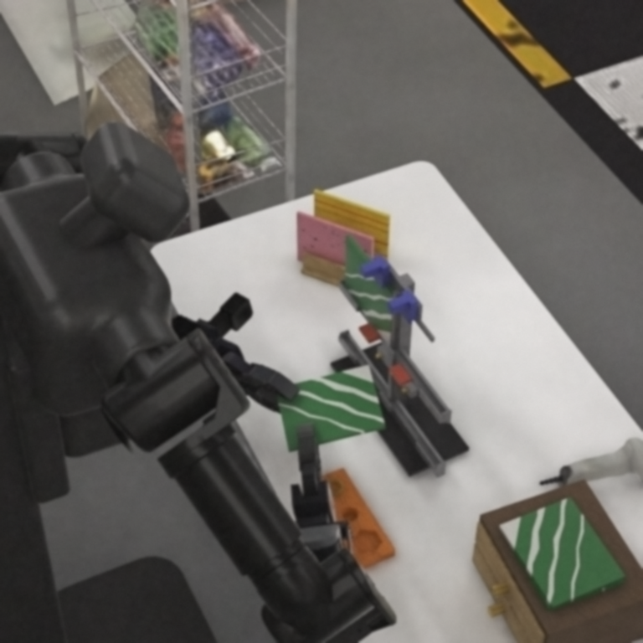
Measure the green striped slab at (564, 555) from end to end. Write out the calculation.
Real span ≈ 15.1 cm
Edge pixels: (535, 510), (589, 593)
Apparent span = √((589 - 535)² + (593 - 510)²) = 99 px
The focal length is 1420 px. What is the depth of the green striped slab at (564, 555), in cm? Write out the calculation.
Distance = focal length × real span / apparent span = 1420 × 15.1 / 99 = 216.6 cm
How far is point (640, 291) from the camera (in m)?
3.610
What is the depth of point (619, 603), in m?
1.999
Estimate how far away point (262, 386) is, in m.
2.199
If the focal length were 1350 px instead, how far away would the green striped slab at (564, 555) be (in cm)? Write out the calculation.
Distance = focal length × real span / apparent span = 1350 × 15.1 / 99 = 205.9 cm
